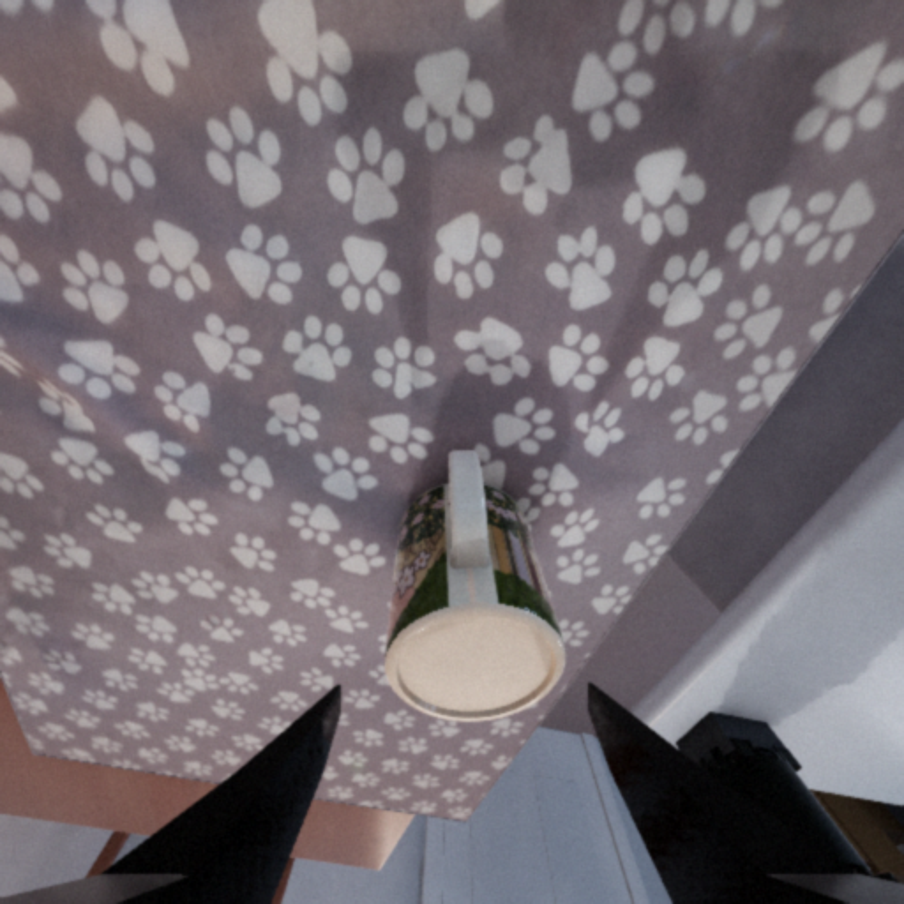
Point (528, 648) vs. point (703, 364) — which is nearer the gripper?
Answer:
point (528, 648)
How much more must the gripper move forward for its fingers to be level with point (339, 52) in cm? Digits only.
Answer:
0.7
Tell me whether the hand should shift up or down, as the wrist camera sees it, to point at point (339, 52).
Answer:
up
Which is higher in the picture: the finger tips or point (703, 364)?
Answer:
point (703, 364)
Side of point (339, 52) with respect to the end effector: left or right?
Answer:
left
